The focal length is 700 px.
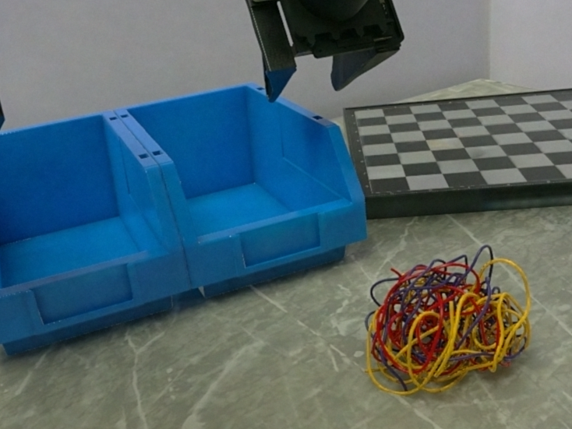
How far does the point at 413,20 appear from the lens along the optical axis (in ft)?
3.405

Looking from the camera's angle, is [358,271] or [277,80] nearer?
[277,80]

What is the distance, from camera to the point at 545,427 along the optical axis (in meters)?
0.393

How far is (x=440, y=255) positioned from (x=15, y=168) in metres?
0.403

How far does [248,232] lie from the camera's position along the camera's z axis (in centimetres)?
52.9

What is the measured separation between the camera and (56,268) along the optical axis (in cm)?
62.2

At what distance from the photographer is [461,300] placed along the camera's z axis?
398 millimetres

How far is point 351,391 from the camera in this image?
435mm

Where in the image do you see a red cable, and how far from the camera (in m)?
(429,357), 0.407 m

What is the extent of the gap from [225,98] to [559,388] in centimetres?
43.7

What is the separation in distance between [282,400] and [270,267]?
13.4 centimetres

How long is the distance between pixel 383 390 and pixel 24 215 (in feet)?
1.359

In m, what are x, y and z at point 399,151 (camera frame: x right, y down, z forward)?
(0.124, -0.069, 0.763)

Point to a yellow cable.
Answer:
(513, 330)

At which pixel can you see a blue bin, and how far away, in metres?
[247,159], 0.754 metres

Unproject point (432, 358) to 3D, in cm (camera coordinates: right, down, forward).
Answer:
(8.6, 8.4, 41.3)

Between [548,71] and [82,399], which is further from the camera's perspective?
[548,71]

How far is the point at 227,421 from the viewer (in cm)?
42.0

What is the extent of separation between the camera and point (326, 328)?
501 mm
